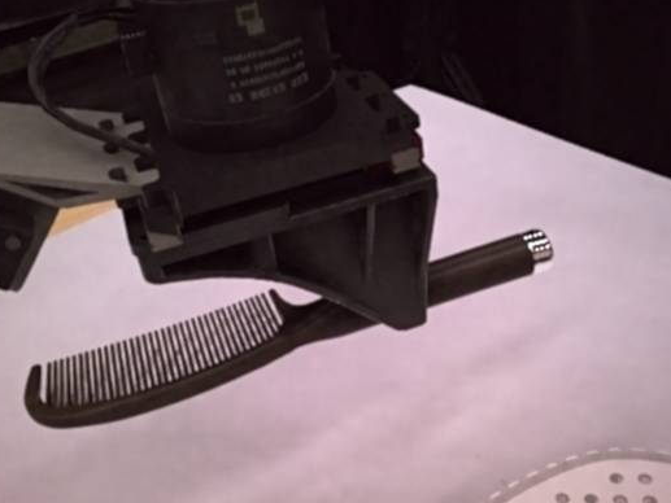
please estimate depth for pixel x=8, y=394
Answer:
Somewhere near 0.460 m.
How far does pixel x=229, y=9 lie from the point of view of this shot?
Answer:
Close to 0.229 m.
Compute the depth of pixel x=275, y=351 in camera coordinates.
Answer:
Roughly 0.315 m.
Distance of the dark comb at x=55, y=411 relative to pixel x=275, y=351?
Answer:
It comes to 0.083 m.
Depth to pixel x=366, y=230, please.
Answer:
Close to 0.282 m.
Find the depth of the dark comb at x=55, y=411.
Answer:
Somewhere near 0.304 m.
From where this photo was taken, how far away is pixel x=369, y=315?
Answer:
It's 0.317 m away.
